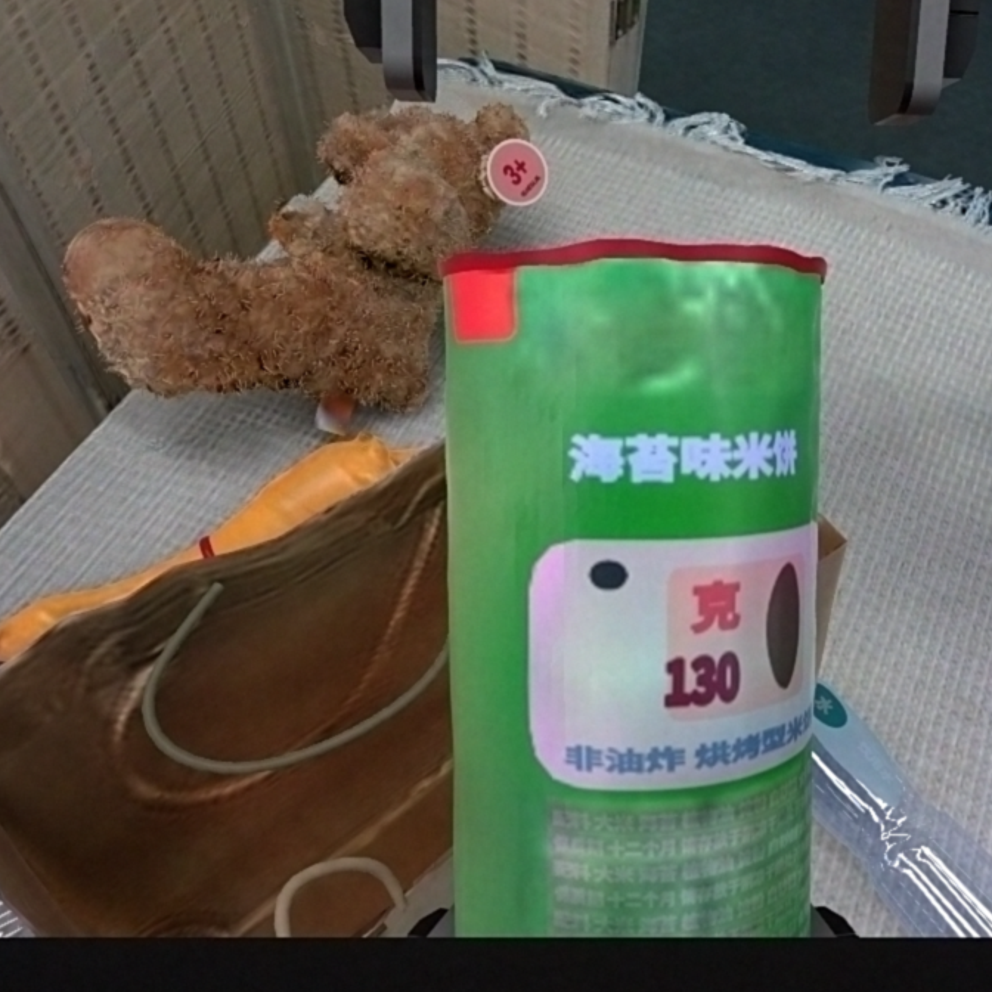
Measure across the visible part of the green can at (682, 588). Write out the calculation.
Actual size ≈ 5.8 cm
Edge pixels: (448, 588), (816, 588)
Size in pixels = 816 − 448 = 368 px
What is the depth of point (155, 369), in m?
0.60
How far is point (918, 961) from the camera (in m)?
0.06
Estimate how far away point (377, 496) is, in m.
0.36
